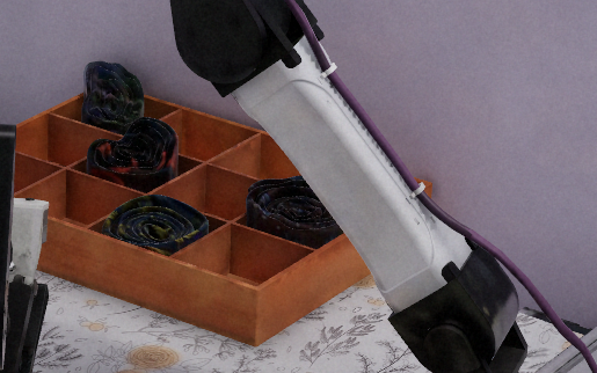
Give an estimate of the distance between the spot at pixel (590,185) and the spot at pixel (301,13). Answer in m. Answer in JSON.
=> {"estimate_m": 0.43}
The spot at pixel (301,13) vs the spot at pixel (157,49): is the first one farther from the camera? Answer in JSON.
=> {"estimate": false}
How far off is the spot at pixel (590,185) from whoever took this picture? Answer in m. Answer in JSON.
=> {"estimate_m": 2.26}
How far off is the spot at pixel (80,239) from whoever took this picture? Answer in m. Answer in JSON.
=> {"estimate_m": 2.24}
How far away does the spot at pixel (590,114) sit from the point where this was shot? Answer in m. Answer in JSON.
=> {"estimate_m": 2.24}
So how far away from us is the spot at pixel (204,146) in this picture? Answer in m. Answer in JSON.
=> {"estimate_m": 2.47}
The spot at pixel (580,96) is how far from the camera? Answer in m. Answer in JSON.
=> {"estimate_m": 2.24}
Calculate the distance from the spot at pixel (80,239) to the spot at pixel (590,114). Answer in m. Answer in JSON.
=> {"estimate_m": 0.42}
